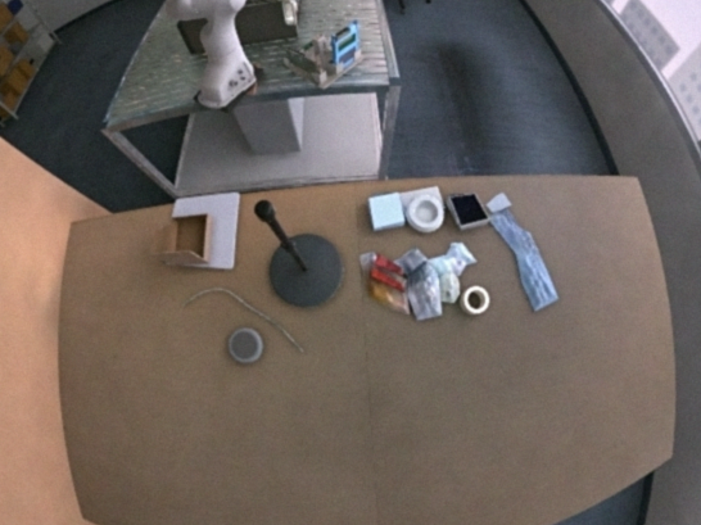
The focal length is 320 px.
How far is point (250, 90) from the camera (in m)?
0.97
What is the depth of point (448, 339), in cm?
83.2
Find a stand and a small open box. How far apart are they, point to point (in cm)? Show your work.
Stand: at (295, 268), depth ≈ 86.1 cm
Small open box: at (469, 215), depth ≈ 89.5 cm
Gap in the image plane ≈ 51.0 cm
Depth gap = 89.5 − 86.1 = 3.4 cm
Total distance = √(gap in the image plane² + depth gap²) = √(51.0² + 3.4²) = 51.1 cm
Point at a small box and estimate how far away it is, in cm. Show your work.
Position in the image: (389, 208)
Edges: (382, 192), (389, 228)
Span in the image = √((389 − 382)² + (228 − 192)²) = 37 px
Physical span ≈ 10.9 cm
Distance = focal length × physical span / span in the image = 320 × 10.9 / 37 = 94.3 cm
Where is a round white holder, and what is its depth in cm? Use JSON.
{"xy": [428, 220], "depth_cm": 91.3}
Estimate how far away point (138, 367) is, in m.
0.78
